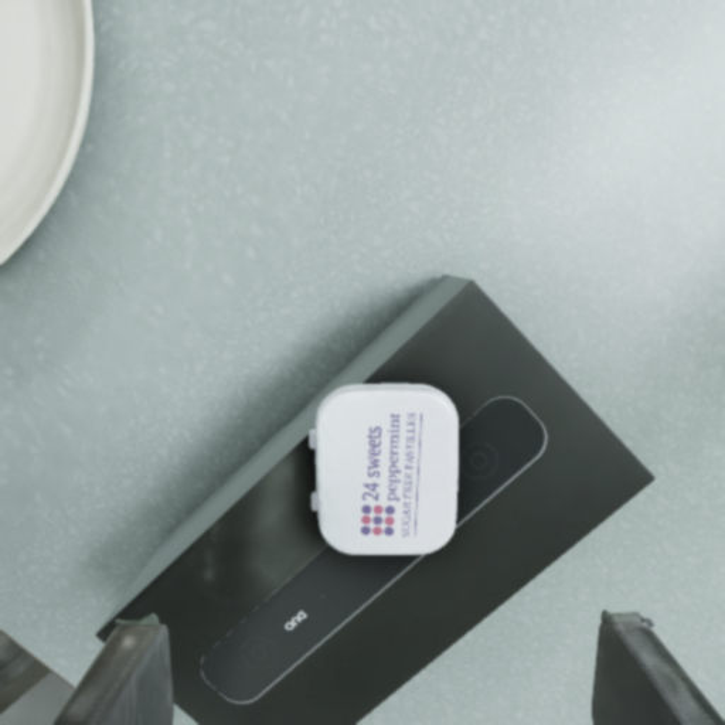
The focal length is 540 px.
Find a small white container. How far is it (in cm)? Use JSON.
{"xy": [397, 426], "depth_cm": 18.0}
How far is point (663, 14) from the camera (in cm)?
23.6
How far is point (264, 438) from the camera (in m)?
0.276
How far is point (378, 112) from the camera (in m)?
0.246
